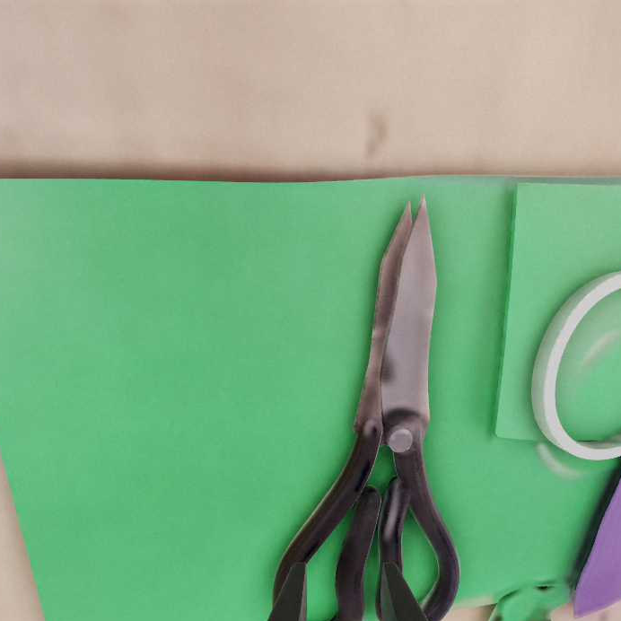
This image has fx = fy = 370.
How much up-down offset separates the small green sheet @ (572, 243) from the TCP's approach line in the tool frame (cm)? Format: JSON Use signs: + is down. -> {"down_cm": -7.5}
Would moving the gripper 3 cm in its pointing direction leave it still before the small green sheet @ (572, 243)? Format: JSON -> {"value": true}
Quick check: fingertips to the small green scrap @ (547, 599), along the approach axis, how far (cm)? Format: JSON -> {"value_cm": 7.1}
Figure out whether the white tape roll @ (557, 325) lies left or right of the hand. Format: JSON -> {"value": "right"}
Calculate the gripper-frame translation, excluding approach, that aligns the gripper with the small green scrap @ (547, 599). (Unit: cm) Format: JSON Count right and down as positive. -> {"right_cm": 11.6, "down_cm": 11.4}
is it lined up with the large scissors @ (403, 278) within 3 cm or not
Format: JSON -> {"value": false}
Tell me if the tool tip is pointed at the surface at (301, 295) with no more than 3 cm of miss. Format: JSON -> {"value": false}
